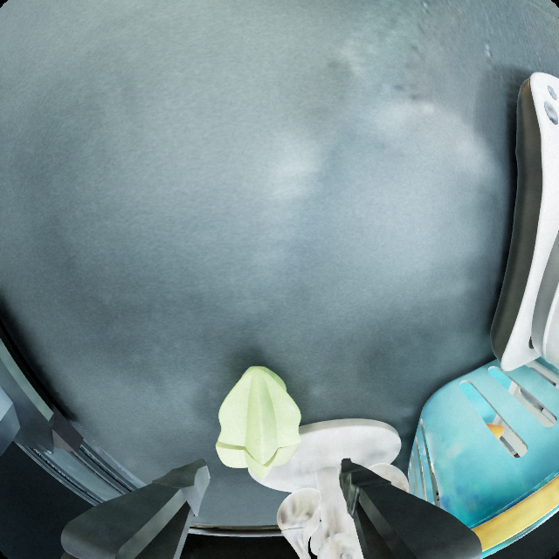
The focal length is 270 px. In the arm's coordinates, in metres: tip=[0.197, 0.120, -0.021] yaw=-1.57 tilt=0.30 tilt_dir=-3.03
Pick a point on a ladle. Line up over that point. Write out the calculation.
Ladle: at (291, 508)
Going straight down, the gripper lands at: (273, 439)
Offset right in the image ≈ 0.010 m
Offset up in the image ≈ -0.069 m
Image right, in the arm's axes = (cos(yaw), sin(yaw)) = (cos(-1.57), sin(-1.57)) = (0.001, -1.000)
Image up, in the arm's axes = (-sin(yaw), cos(yaw)) = (1.000, 0.001)
Move = offset right * image right + offset up * image up = 0.010 * (0.001, -1.000) + (-0.069) * (1.000, 0.001) = (-0.069, -0.010) m
New position = tip + move = (0.197, 0.120) + (-0.069, -0.010) = (0.128, 0.110) m
Length of the move = sqrt((-0.069)^2 + (-0.010)^2) = 0.070 m
Lined up already (within 0.02 m)? 0.070 >= 0.02, so no
